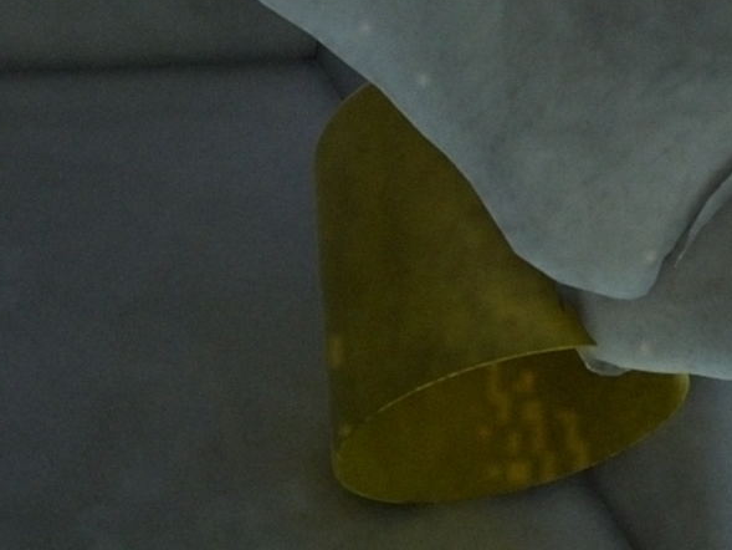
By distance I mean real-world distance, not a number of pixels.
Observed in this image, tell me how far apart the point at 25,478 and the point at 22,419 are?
0.017 meters

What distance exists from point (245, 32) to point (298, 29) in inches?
0.78

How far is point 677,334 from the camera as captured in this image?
170 mm

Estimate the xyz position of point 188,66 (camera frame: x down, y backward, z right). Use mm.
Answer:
(-73, -383, -62)

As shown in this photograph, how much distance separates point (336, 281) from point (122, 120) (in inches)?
6.06

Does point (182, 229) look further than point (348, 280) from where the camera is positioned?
Yes

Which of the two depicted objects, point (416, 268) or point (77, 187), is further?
point (77, 187)

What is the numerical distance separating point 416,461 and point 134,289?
93mm

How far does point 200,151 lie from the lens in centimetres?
34.6

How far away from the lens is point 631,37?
14.5 centimetres

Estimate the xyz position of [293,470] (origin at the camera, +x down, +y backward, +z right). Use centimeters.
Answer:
(4.7, -25.3, -1.7)

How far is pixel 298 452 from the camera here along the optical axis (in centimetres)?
25.7

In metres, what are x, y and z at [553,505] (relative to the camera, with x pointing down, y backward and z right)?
(0.057, -0.258, 0.046)

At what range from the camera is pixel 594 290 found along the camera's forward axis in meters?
0.179

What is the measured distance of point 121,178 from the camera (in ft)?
1.074

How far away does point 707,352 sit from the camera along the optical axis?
6.50 inches

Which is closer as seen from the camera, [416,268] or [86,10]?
[416,268]

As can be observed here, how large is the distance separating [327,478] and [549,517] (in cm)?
5.5

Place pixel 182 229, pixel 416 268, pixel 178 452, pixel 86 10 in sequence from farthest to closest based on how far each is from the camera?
1. pixel 86 10
2. pixel 182 229
3. pixel 178 452
4. pixel 416 268

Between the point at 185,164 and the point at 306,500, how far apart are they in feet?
0.437

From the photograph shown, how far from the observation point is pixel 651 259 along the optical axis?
16.9cm

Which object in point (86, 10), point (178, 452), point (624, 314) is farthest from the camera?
point (86, 10)

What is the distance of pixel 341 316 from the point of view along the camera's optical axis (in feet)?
0.718
